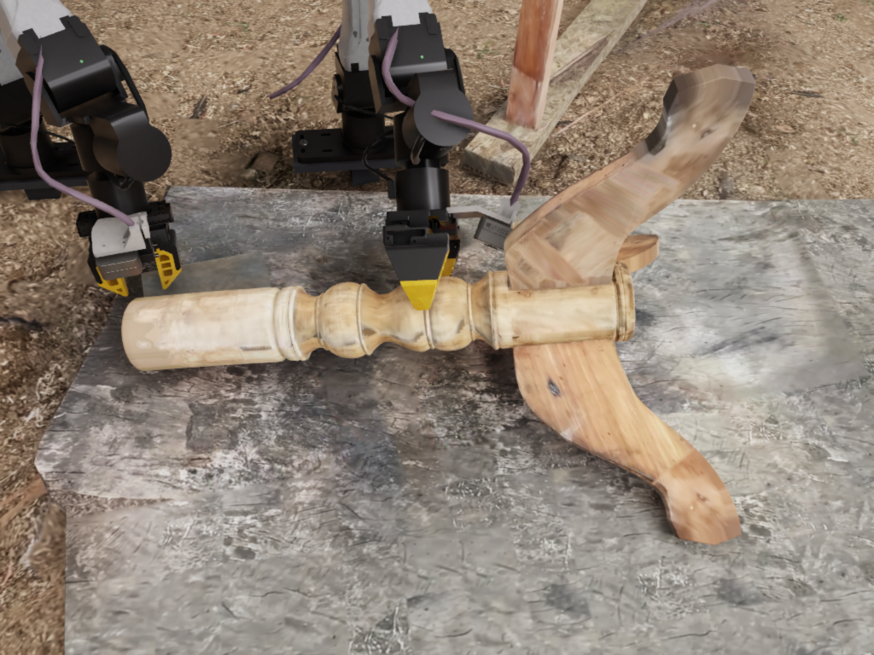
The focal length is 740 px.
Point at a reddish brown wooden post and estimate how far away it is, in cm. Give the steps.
Location: (533, 52)
Endpoints: (513, 58), (552, 65)
Size in the image = √((552 - 513)² + (65 - 58)²) = 40 px
Real size ≈ 6.1 cm
Depth = focal length × real size / size in the image = 740 × 6.1 / 40 = 112.8 cm
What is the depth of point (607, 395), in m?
0.723
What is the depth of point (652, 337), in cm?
88.5
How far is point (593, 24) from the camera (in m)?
1.380
